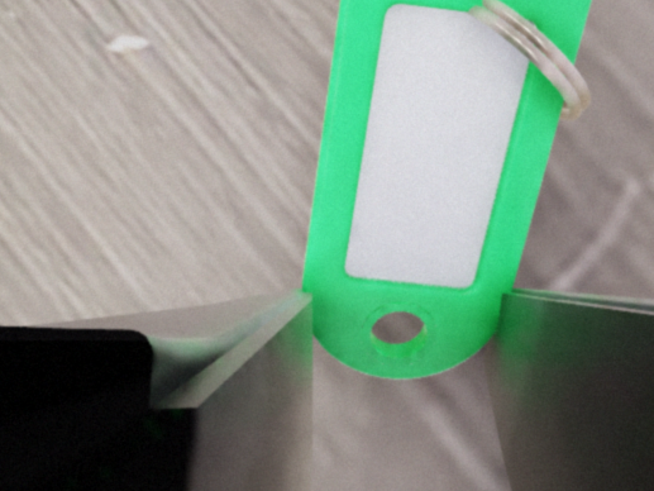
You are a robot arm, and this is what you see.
Question: Estimate the distance from the camera to the spot at (328,418).
1. 12.6 cm
2. 6.1 cm
3. 8.8 cm
Answer: 1

Question: Estimate the distance from the camera to the small ring at (574,104).
1. 1.1 cm
2. 3.8 cm
3. 7.3 cm
4. 2.0 cm
Answer: 3

Question: Estimate the distance from the camera to the spot at (516,467).
1. 17.3 cm
2. 37.3 cm
3. 3.7 cm
4. 8.0 cm
Answer: 4

Question: Estimate the distance from the camera to the spot at (526,310).
1. 55.0 cm
2. 14.6 cm
3. 28.3 cm
4. 7.5 cm
Answer: 4

Question: Estimate the distance from the camera to the spot at (614,257).
1. 13.2 cm
2. 7.0 cm
Answer: 1

Question: Estimate the distance from the camera to the spot at (363,313).
1. 1.8 cm
2. 0.8 cm
3. 3.9 cm
4. 8.6 cm
Answer: 4

Question: The spot at (266,478) vs the spot at (616,108): is the first one nearer the camera?
1. Yes
2. No
Answer: 1

